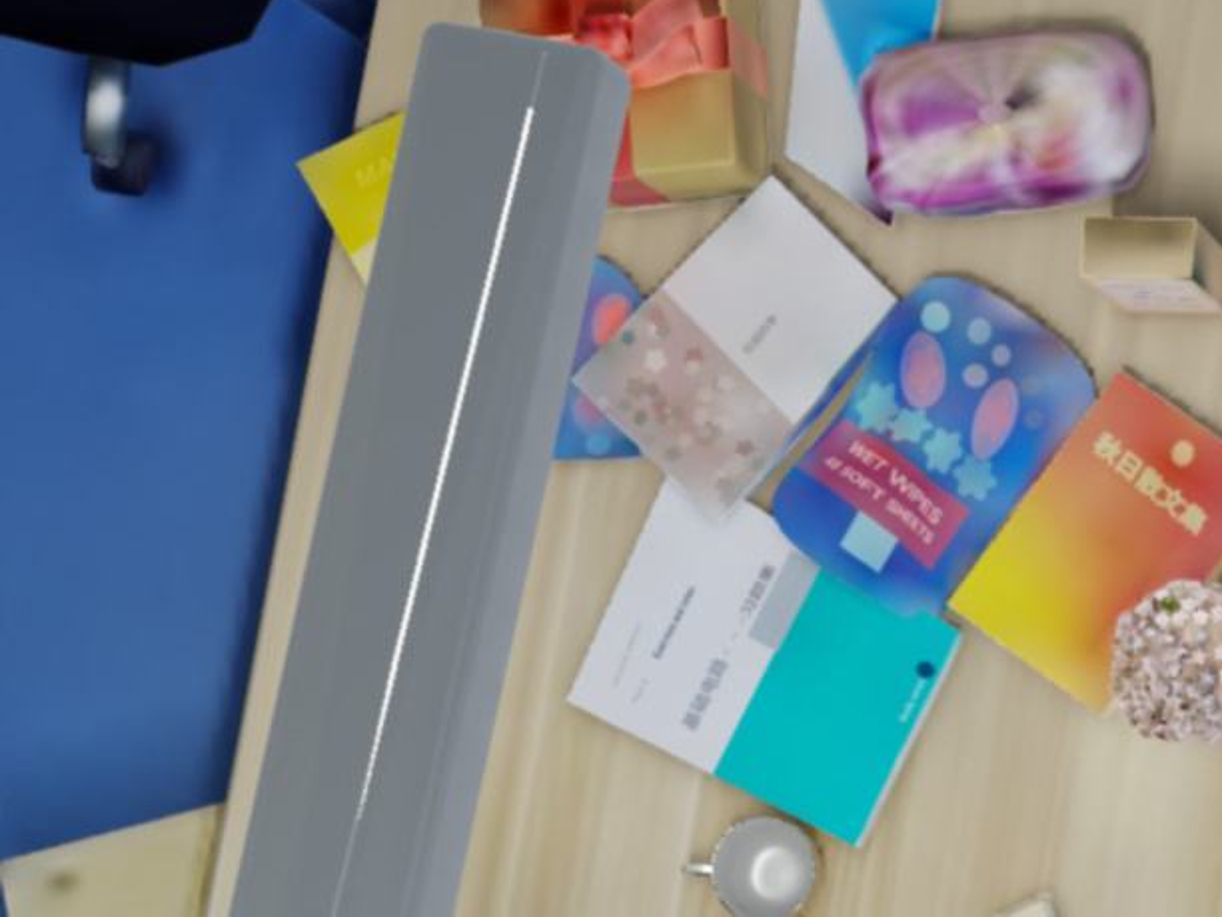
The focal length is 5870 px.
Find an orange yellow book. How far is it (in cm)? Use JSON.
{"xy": [1179, 490], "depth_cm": 440.3}
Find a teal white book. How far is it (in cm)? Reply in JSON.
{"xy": [787, 658], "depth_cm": 446.4}
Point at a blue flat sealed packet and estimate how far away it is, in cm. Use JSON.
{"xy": [855, 506], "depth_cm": 446.0}
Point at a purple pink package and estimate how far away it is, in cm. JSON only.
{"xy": [1025, 120], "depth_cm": 445.0}
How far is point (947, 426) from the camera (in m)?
4.449
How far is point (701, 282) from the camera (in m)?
4.514
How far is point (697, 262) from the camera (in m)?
4.515
